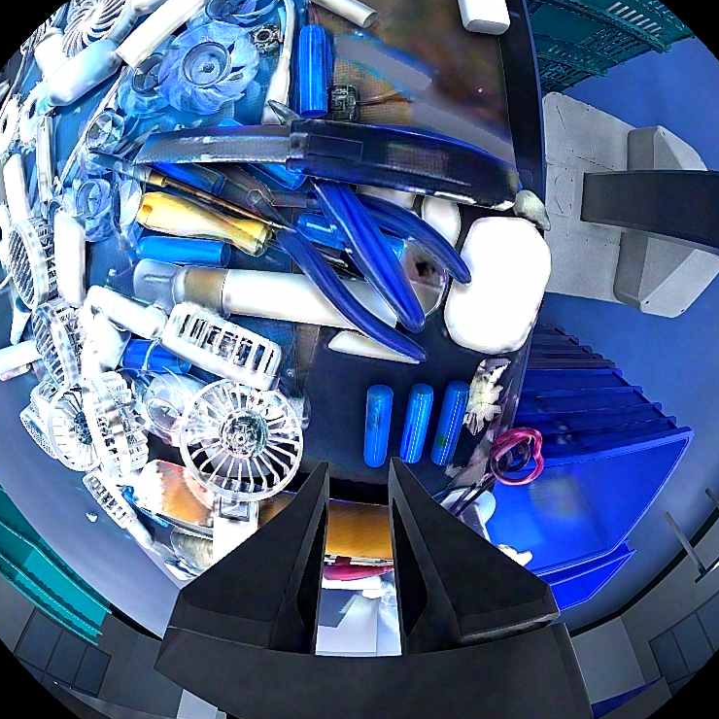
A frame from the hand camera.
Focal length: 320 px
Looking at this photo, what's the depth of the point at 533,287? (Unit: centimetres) 14.7 cm
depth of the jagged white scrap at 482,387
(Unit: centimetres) 17.7 cm
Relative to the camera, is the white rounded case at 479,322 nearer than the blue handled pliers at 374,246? no
